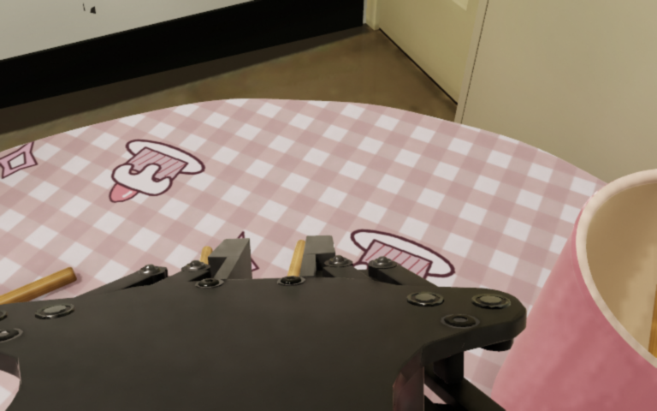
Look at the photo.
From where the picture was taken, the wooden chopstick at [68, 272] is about 0.277 metres away.
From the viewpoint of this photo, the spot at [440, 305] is 0.089 metres away.
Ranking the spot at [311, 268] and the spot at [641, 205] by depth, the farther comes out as the spot at [641, 205].
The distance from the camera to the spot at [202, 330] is 0.082 metres.
